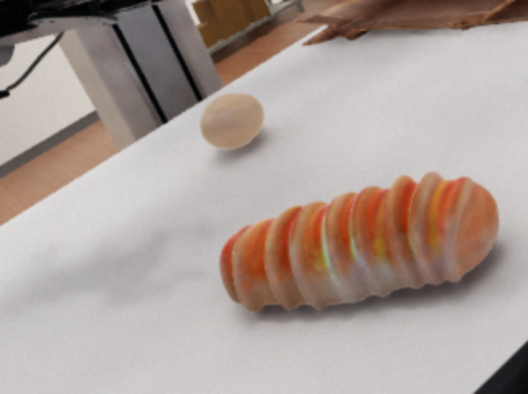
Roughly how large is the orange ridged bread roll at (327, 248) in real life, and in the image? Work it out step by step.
Actual size ≈ 15.0 cm
Opposite edges: (219, 271), (498, 214)
Size in pixels = √((498 - 219)² + (271 - 214)²) = 285 px
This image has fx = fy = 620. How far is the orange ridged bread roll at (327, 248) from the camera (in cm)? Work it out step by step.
Distance from the camera = focal length × actual size / size in pixels = 620 × 15.0 / 285 = 32.6 cm
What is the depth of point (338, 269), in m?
0.315
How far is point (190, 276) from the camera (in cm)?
43.0
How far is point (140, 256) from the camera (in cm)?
49.2
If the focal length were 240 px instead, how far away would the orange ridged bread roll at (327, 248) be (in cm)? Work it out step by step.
Distance from the camera = focal length × actual size / size in pixels = 240 × 15.0 / 285 = 12.6 cm
